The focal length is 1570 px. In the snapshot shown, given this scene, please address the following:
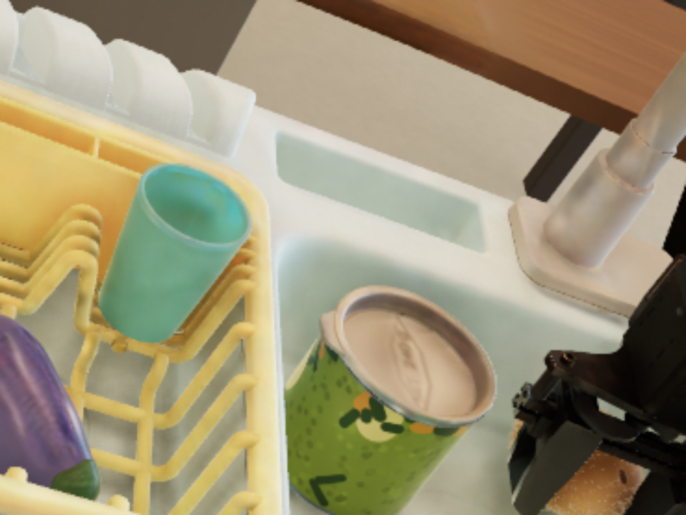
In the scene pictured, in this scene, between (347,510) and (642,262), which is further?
(642,262)

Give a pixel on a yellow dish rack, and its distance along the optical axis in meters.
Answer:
(28, 139), 0.531 meters

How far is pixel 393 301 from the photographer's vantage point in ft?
1.880

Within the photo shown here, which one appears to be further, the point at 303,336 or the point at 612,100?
the point at 612,100

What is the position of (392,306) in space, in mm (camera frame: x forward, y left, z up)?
(574, -18, -18)

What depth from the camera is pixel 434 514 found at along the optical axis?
594mm

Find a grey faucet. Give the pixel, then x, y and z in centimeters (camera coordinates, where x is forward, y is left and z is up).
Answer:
(627, 184), at (62.1, -11.3, 2.9)

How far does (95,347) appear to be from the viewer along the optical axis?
0.532 metres

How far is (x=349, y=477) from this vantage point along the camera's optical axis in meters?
0.547

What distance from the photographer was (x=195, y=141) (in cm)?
58.4

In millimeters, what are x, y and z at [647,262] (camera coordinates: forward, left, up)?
(673, -131, -2)

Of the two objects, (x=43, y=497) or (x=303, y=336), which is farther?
(x=303, y=336)

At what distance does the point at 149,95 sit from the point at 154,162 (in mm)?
30

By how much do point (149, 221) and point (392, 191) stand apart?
0.161m

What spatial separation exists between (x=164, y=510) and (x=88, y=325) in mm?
69

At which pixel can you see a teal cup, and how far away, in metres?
(169,234), 0.506 metres

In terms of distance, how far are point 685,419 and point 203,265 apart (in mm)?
180

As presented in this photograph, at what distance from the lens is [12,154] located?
53.3 cm

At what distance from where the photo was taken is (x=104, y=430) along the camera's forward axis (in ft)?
1.750

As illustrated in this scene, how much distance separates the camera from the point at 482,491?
0.614 metres

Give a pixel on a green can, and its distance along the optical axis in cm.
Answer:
[343, 419], 53.7 cm
